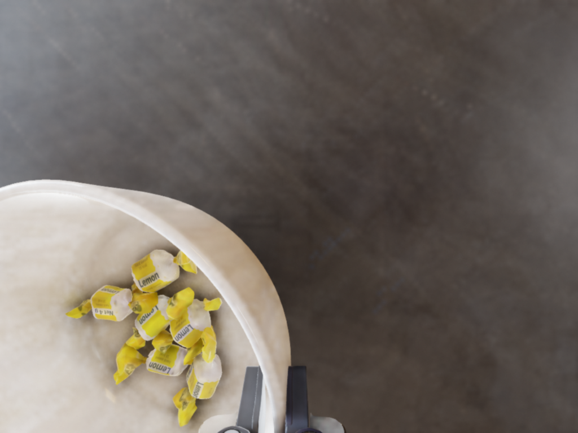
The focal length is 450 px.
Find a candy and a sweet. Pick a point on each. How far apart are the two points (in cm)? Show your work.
Candy: pixel (157, 267), depth ≈ 21.4 cm
Sweet: pixel (200, 373), depth ≈ 21.4 cm
Gap across the image ≈ 5.4 cm
Depth gap = 21.4 - 21.4 = 0.0 cm
Total distance = √(gap across the image² + depth gap²) = √(5.4² + 0.0²) = 5.4 cm
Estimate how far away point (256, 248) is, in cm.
25.9
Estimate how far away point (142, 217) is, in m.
0.142
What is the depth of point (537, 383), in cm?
22.6
